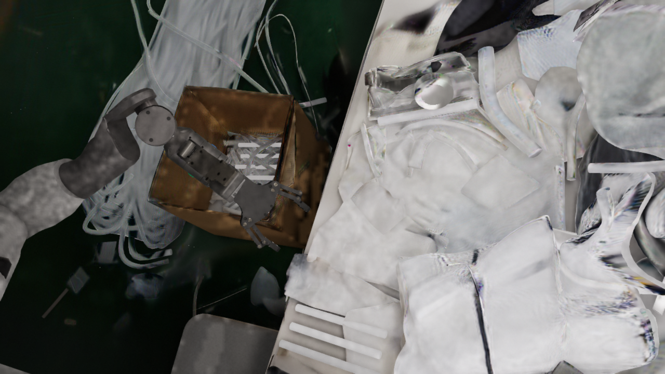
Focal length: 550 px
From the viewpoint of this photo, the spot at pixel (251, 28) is 2.199 m away.
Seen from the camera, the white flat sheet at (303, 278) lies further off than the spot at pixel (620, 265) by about 0.361 m.
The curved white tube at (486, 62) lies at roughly 1.088 m from the camera.
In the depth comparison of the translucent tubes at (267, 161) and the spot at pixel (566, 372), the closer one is the spot at pixel (566, 372).
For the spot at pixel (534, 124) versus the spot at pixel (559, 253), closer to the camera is the spot at pixel (559, 253).
